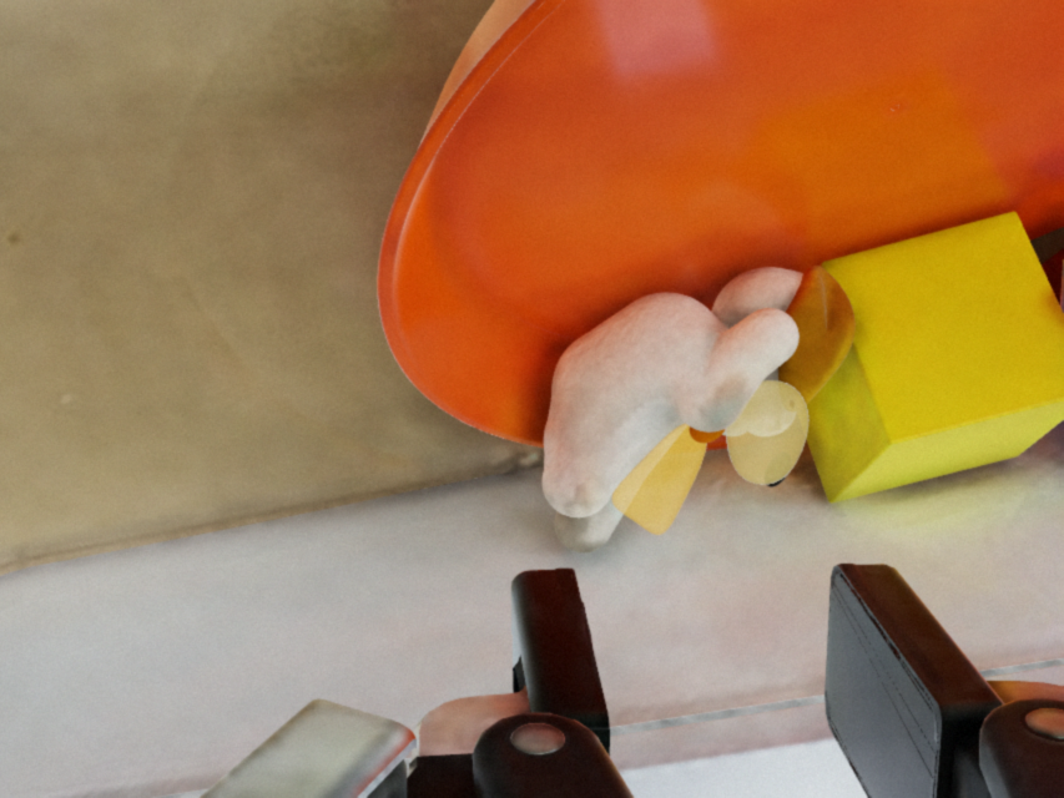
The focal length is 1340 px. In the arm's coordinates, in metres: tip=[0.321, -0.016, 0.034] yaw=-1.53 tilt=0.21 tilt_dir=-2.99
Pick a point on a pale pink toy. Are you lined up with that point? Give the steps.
Pale pink toy: at (645, 425)
Spot straight below the gripper: (590, 300)
Error right in the picture ~ 0.008 m
Error up in the picture ~ -0.018 m
Picture right, in the arm's axes = (cos(yaw), sin(yaw)) = (cos(-1.53), sin(-1.53)) = (0.041, -0.999)
Picture up, in the arm's axes = (-sin(yaw), cos(yaw)) = (0.999, 0.041)
Move = error right * picture right + error up * picture up = 0.008 * (0.041, -0.999) + (-0.018) * (0.999, 0.041) = (-0.018, -0.009) m
Goal = tip + move = (0.321, -0.016) + (-0.018, -0.009) = (0.303, -0.025) m
Distance to move = sqrt((-0.018)**2 + (-0.009)**2) = 0.02012 m
Lined up (within 0.02 m)? 0.02012 >= 0.02, so no
